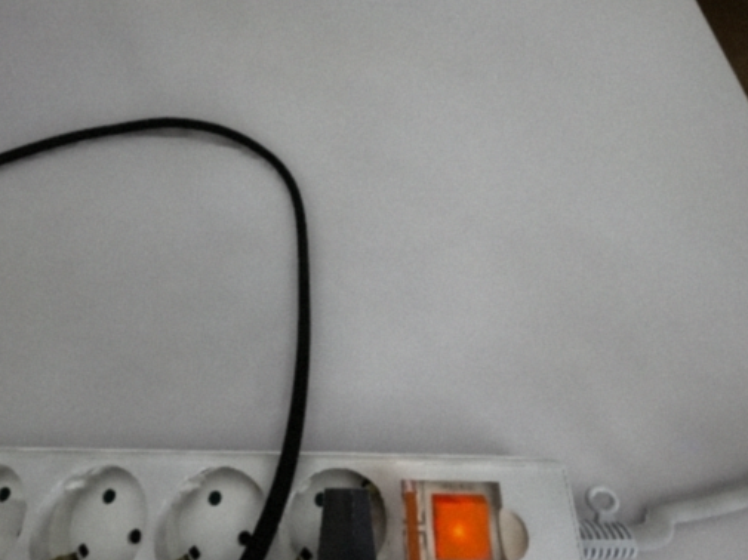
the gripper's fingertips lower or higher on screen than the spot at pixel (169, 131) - lower
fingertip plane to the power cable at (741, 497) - 5 centimeters
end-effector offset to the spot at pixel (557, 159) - right 14 centimeters; up 14 centimeters; forward 16 centimeters
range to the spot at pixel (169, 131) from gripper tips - 26 centimeters
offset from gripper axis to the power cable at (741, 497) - right 17 centimeters; down 3 centimeters
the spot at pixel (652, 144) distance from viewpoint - 23 centimeters
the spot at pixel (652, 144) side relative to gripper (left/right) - right
